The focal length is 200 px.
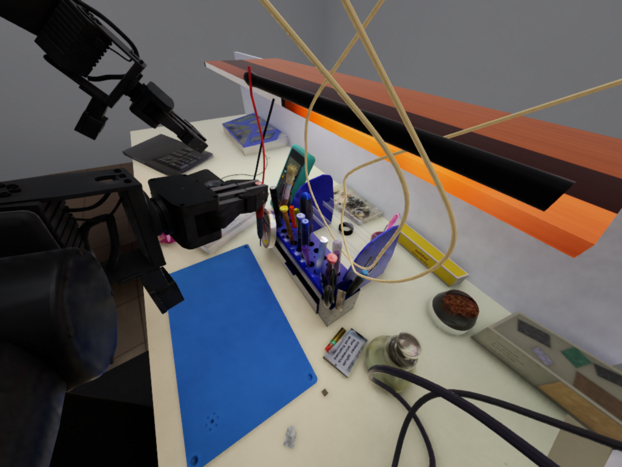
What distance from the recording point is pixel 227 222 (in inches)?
9.41

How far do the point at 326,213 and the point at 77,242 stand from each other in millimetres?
436

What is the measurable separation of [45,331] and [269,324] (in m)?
0.317

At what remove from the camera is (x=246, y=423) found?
283 millimetres

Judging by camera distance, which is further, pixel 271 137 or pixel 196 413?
pixel 271 137

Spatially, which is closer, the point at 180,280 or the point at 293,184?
the point at 180,280

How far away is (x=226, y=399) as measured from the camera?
0.301 meters

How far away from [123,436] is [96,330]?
0.697m

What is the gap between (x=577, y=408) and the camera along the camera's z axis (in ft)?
0.935

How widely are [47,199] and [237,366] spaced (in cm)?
31.2

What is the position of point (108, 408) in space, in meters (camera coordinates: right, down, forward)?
(-0.504, 0.435, 0.506)

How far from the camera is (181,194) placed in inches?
8.39

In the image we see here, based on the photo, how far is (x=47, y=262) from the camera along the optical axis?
0.101 meters

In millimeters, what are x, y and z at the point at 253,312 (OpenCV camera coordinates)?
(-111, 152, 393)

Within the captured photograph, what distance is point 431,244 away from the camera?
0.480m

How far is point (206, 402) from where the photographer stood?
11.74 inches

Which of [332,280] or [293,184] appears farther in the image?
[293,184]
